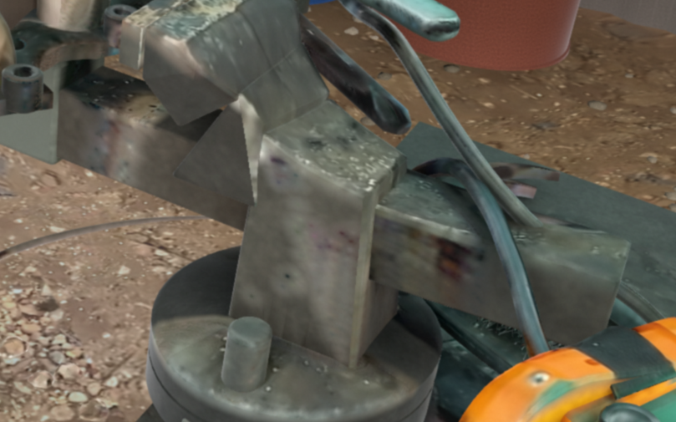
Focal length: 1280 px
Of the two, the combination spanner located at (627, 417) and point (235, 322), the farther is point (235, 322).
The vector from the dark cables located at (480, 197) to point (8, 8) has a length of 28.8 centimetres.
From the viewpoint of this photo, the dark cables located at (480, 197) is 68.0 centimetres away.
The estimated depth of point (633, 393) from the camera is 50.3 centimetres.
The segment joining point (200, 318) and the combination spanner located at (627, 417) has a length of 33.3 centimetres.
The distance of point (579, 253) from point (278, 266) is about 17.0 centimetres.
